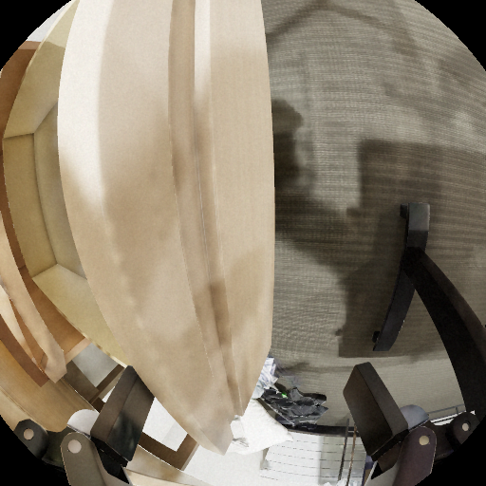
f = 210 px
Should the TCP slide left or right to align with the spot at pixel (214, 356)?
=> Left!
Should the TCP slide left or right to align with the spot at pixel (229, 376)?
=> Left!
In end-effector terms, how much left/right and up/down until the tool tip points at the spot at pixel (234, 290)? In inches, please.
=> Needs 0.3 inches to the left and 1.2 inches up to point at the spot at pixel (234, 290).
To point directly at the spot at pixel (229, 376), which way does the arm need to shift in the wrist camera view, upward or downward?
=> Shift down, then it points at the spot at pixel (229, 376).
